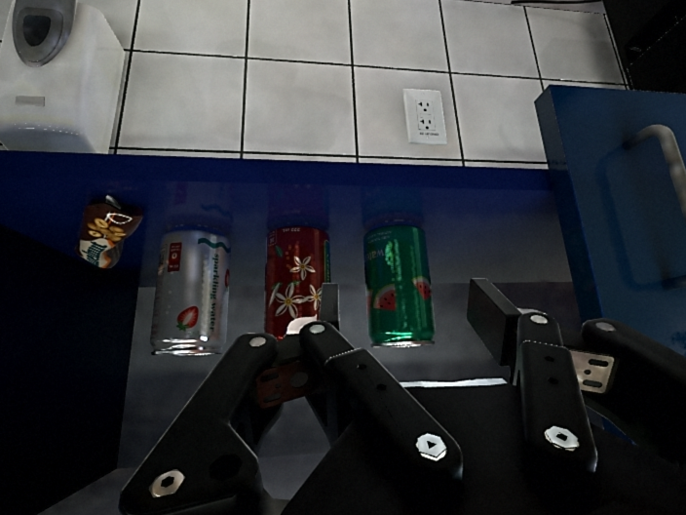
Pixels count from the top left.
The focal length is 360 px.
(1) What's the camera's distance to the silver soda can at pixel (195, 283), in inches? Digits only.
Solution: 11.3
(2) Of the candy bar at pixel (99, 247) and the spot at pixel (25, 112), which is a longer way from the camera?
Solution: spot at pixel (25, 112)
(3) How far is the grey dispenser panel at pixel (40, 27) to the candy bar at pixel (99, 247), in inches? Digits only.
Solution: 18.7
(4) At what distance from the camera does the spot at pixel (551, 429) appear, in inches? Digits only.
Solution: 2.8
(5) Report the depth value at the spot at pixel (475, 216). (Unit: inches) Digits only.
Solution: 12.0
